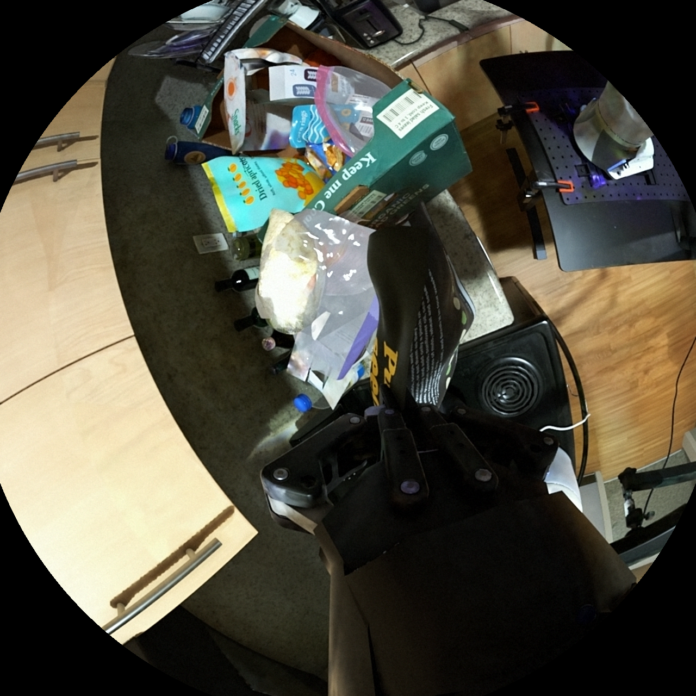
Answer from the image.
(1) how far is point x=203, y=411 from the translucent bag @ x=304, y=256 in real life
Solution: 44.3 centimetres
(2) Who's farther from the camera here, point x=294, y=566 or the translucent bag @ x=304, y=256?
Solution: Point x=294, y=566
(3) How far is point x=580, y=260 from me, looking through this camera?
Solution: 39.6 centimetres
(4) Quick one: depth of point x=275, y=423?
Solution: 67.7 centimetres
